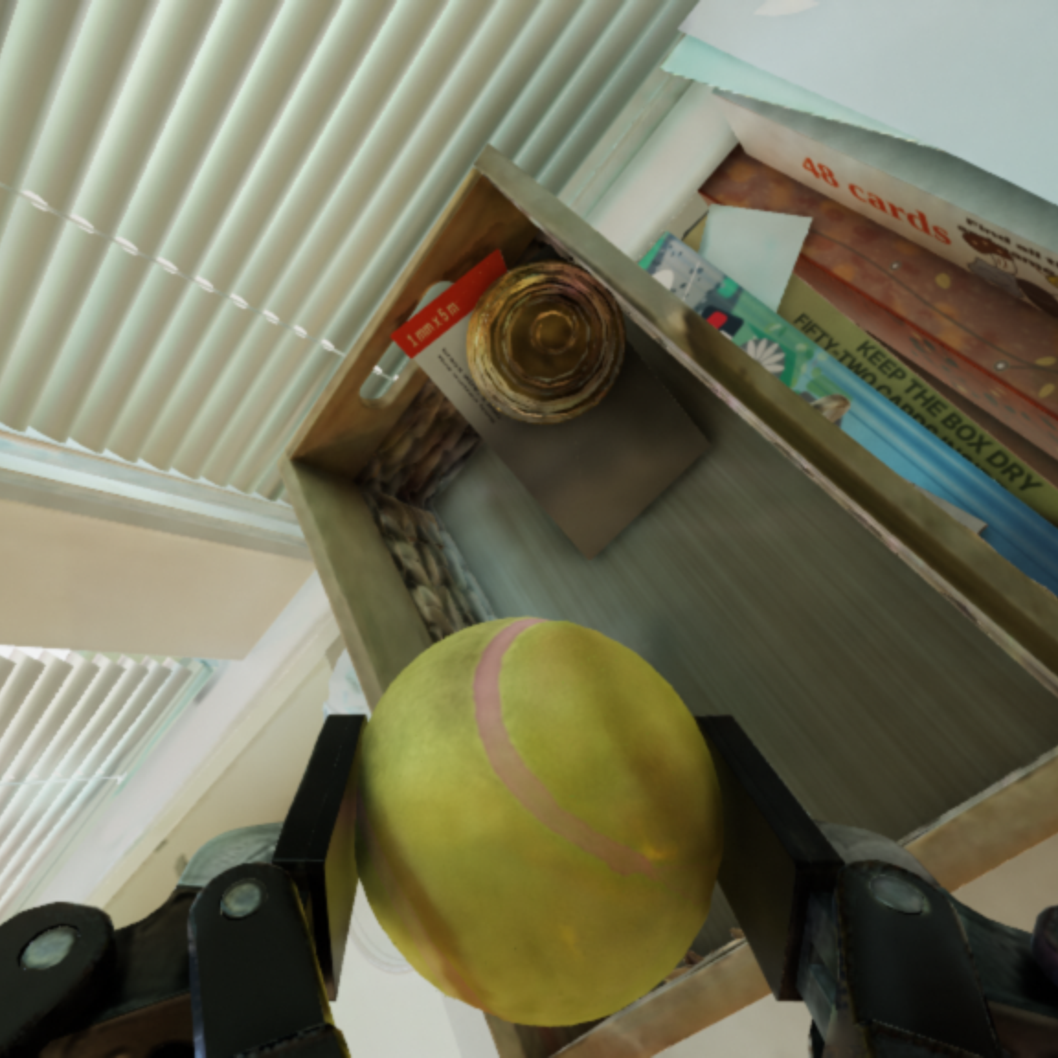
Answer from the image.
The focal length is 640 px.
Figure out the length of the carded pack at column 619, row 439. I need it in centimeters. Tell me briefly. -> 14.0 cm or so.
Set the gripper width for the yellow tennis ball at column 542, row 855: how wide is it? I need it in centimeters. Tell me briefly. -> 5.5 cm or so.
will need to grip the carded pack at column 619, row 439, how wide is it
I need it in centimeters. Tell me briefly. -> 8.5 cm, roughly.
